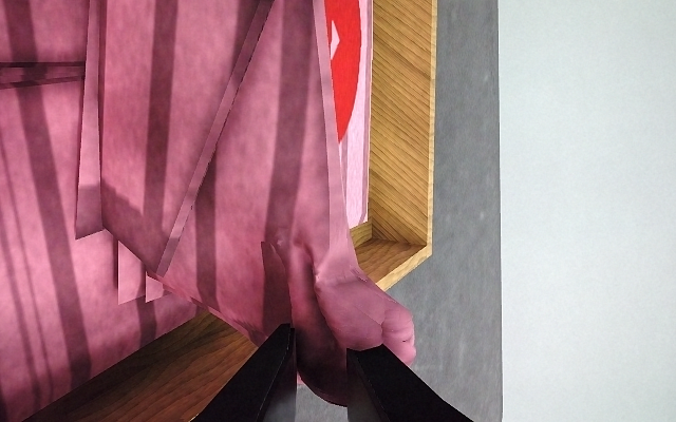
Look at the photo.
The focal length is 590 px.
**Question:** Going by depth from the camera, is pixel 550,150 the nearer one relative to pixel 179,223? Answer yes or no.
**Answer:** No.

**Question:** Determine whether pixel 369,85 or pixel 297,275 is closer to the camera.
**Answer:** Pixel 297,275.

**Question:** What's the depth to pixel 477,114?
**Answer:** 538 millimeters.

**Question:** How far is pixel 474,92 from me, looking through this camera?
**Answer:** 522 millimeters.

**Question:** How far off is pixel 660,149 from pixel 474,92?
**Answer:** 187 millimeters.

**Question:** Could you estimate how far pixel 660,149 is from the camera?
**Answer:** 551 millimeters.

